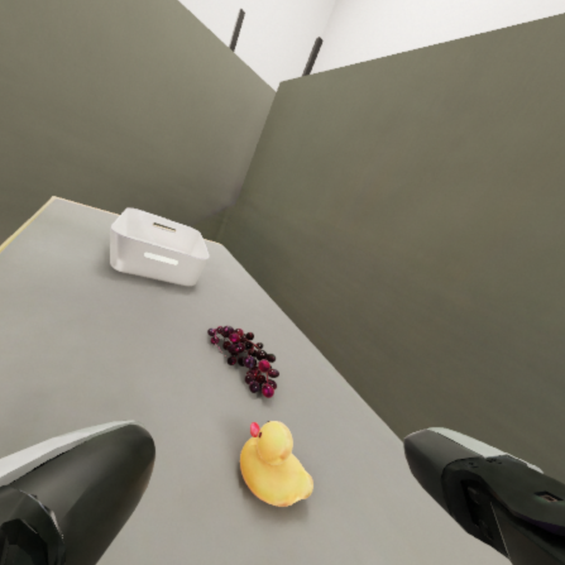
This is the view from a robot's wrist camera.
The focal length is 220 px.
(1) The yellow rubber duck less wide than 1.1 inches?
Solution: nope
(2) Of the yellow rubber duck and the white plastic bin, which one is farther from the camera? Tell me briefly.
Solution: Farther: the white plastic bin
